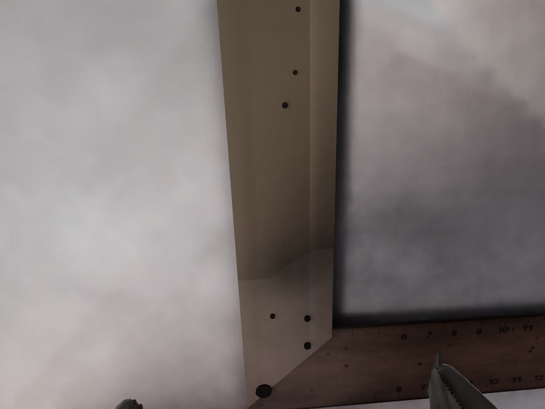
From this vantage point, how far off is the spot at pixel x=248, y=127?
11.8 cm
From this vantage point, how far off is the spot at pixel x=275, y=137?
12.0 cm
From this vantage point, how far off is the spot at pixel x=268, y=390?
15.4 cm
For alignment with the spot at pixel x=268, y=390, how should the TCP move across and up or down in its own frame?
0.9 cm left; 4.8 cm down
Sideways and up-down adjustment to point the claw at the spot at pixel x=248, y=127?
0.9 cm left; 5.0 cm up
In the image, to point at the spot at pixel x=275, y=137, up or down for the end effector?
Up
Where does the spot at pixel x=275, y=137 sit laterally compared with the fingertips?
0.1 cm left
